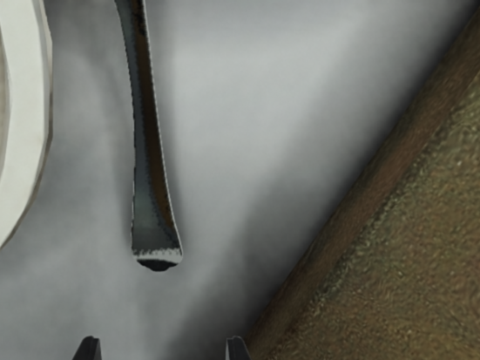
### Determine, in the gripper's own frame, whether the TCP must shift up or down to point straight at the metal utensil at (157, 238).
Shift down.

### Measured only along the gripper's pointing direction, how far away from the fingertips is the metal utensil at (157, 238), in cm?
8.1 centimetres along the approach axis.

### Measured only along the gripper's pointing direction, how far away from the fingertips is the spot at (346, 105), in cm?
8.7 centimetres along the approach axis.

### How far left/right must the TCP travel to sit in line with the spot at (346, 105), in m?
0.057 metres to the right.

